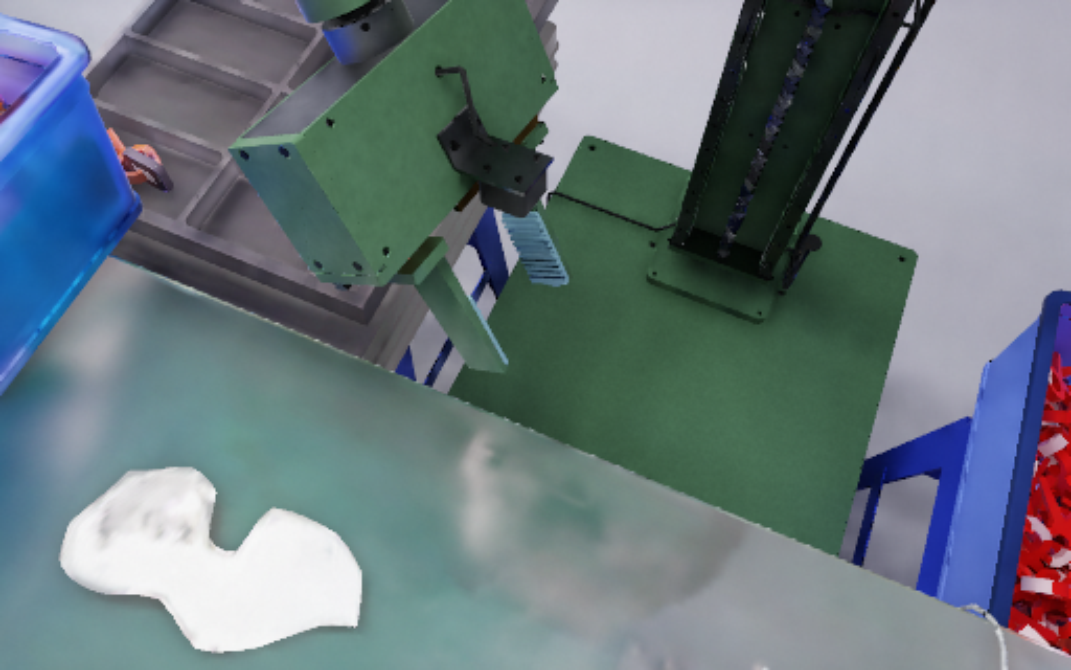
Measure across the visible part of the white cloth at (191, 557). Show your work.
Actual span ≈ 17.8 cm
Endpoints: (83, 510), (354, 628)
Apparent span = √((354 - 83)² + (628 - 510)²) = 296 px
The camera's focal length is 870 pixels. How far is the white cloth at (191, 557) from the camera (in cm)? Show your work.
Depth = focal length · actual span / apparent span = 870 · 17.8 / 296 = 52.3 cm
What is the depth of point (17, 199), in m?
0.533
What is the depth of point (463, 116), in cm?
38.4
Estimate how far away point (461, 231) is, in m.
0.940
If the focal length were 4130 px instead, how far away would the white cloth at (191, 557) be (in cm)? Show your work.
Depth = focal length · actual span / apparent span = 4130 · 17.8 / 296 = 248.4 cm
